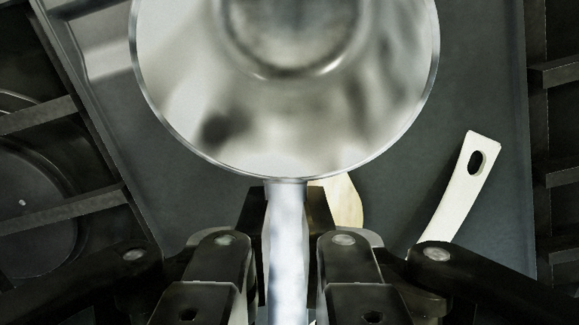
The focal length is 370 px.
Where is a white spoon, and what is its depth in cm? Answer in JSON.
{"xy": [442, 224], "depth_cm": 21.3}
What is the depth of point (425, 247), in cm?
7.9
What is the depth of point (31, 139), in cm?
26.0
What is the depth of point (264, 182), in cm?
10.4
